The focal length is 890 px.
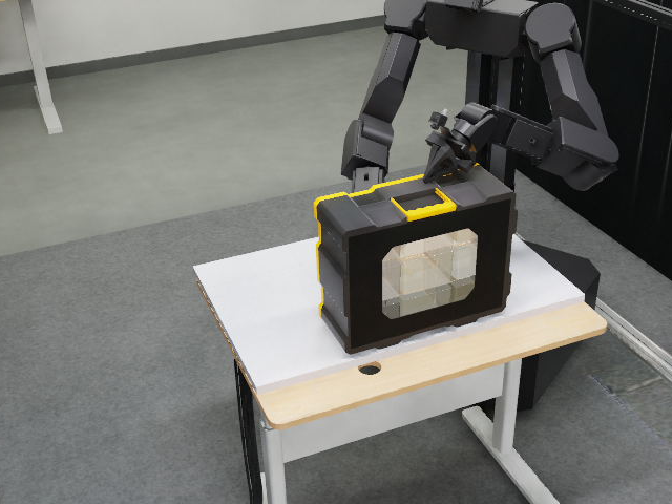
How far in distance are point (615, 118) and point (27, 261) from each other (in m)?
2.279

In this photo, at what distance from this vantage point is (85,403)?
2.738 m

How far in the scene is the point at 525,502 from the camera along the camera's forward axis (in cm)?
236.0

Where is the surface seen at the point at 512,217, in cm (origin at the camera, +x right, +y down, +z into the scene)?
(37.1, -7.2, 187.5)

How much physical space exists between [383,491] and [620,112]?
5.422 feet

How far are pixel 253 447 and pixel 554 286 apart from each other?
81.8cm

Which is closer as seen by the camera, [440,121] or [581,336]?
[440,121]

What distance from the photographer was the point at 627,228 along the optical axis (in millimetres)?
3346

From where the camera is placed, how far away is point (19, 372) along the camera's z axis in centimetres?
287.7

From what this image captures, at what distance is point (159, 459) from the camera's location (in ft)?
8.293

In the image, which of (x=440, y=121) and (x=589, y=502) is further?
(x=589, y=502)

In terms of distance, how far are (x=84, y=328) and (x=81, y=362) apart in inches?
7.64

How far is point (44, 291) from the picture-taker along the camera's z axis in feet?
10.744

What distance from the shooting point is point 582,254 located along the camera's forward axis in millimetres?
3390

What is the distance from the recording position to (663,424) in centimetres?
259.7

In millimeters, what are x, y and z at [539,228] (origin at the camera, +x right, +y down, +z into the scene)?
(810, -94, 3565)

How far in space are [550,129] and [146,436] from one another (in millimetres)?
1460

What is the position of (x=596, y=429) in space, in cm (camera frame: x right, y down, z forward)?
(75.4, 51.4, 258.5)

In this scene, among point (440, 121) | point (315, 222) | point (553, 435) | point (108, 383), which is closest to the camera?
point (440, 121)

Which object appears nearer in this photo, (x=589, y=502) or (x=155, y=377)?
(x=589, y=502)

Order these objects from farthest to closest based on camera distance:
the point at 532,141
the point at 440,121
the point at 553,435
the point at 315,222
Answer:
the point at 315,222 > the point at 553,435 > the point at 532,141 > the point at 440,121

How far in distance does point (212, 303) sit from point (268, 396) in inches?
13.36

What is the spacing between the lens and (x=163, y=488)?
243.2cm
